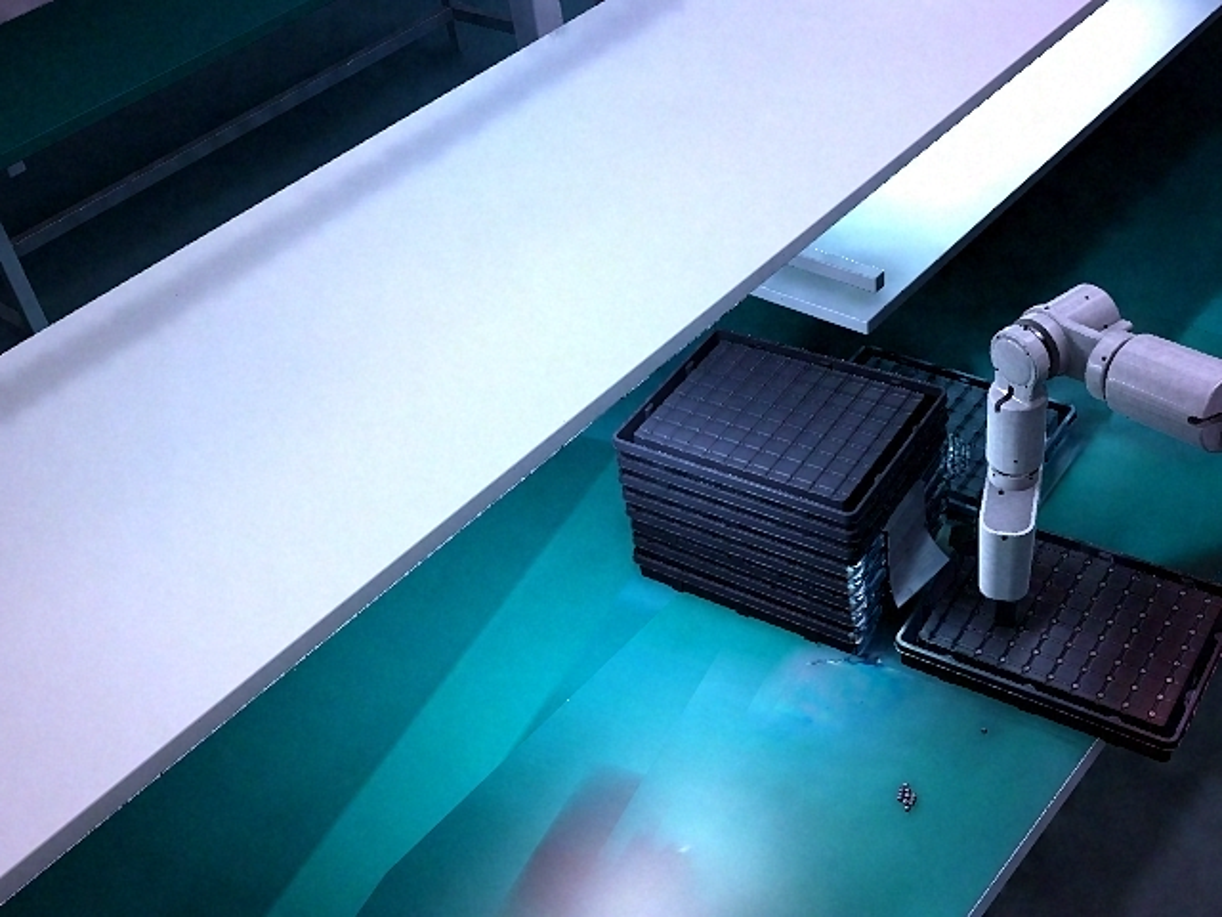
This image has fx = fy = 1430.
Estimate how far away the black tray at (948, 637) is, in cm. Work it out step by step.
Real span ~ 29.3 cm
Opposite edges: (935, 577), (1210, 681)
Span in the image = sqrt((1210 - 935)**2 + (681 - 577)**2) = 294 px
Depth = focal length * real span / span in the image = 1430 * 29.3 / 294 = 142.5 cm
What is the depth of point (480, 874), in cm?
135.9
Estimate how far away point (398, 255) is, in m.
1.239
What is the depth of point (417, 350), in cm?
112.2
